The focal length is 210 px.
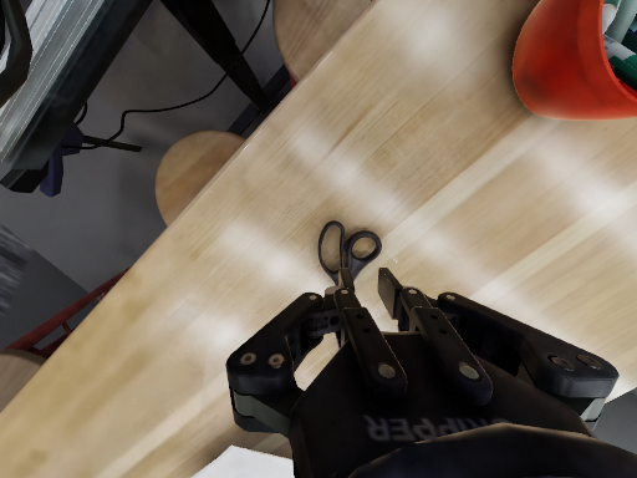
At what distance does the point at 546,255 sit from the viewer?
24.4cm

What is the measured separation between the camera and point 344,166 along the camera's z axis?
0.220 m

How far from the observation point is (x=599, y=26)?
0.121 m

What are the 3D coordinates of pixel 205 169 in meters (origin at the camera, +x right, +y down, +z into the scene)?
(-0.283, -0.173, 0.524)

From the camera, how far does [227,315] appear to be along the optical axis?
26.9cm

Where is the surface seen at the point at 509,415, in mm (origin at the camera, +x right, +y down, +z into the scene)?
(53, 49, 58)

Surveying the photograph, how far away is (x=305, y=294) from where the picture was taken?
117 millimetres

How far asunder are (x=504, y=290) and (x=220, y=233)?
0.348 metres

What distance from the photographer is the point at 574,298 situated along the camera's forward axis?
258mm

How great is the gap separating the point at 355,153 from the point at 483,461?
223 millimetres

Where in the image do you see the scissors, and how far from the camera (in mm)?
(360, 264), 237 mm

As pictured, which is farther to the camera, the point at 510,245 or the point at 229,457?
the point at 229,457

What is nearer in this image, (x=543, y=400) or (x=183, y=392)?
(x=543, y=400)

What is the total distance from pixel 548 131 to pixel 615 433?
5.619 ft

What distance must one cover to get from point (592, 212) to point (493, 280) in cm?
12.3

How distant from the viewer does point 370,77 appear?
7.83 inches

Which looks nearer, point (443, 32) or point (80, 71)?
point (443, 32)

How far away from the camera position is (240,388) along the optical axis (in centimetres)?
7.0
